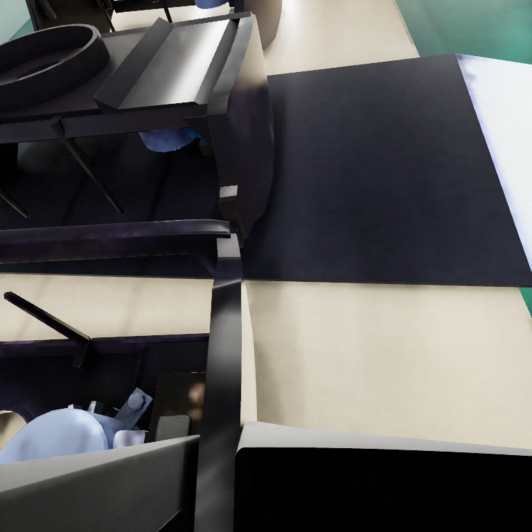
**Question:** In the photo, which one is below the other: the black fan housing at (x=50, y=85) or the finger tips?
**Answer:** In the photo, the finger tips are below the black fan housing at (x=50, y=85).

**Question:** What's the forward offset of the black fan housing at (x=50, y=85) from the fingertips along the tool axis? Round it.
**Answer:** Looks like 0.04 m.

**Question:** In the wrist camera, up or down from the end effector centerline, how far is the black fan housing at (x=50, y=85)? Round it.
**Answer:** Target offset 0.11 m up.

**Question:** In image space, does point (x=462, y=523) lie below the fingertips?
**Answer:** Yes.

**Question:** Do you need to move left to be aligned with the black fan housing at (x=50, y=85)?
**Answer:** Yes.

